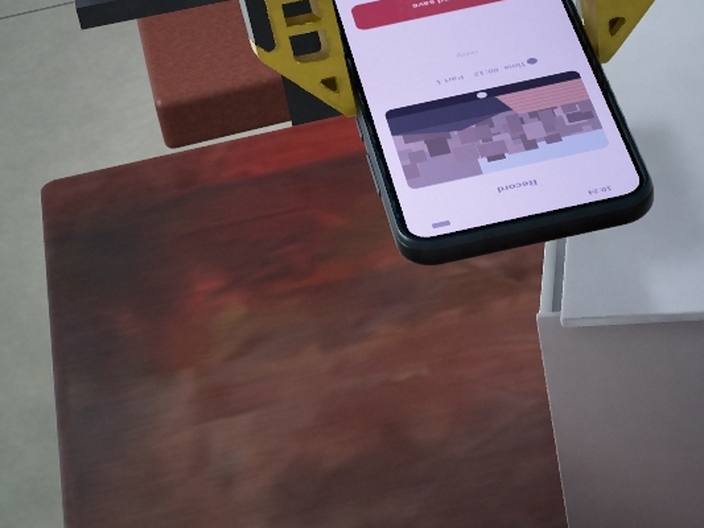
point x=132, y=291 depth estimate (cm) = 104.7
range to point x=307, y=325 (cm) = 101.4
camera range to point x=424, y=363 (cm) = 98.7
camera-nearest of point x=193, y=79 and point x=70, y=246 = point x=70, y=246
